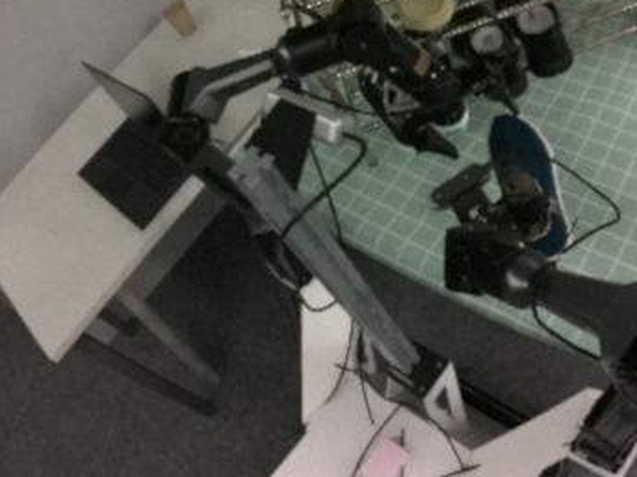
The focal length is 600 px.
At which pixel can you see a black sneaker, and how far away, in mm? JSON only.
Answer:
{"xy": [539, 49], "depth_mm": 930}

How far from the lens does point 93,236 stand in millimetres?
1341

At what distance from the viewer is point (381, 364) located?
68.55 inches

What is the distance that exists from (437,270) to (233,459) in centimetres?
110.5

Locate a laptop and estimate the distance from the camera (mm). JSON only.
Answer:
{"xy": [140, 171], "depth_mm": 1367}

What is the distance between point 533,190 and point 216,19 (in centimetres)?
114.2

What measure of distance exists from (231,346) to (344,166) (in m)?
1.015

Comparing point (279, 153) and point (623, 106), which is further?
point (623, 106)

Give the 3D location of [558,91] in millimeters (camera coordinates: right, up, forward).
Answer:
(453, 264, 1039)

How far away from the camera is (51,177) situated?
1.531m

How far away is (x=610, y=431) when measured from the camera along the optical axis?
596mm

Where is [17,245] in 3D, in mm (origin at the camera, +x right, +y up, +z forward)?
(-784, -42, 1437)

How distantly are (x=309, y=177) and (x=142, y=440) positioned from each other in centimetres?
123.3

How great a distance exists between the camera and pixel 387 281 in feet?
6.140

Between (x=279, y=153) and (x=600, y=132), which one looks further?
(x=600, y=132)

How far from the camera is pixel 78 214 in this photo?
140.3 cm

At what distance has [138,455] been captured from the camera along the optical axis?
187.0cm

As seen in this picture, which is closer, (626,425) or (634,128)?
(626,425)

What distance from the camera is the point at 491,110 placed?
1.077m
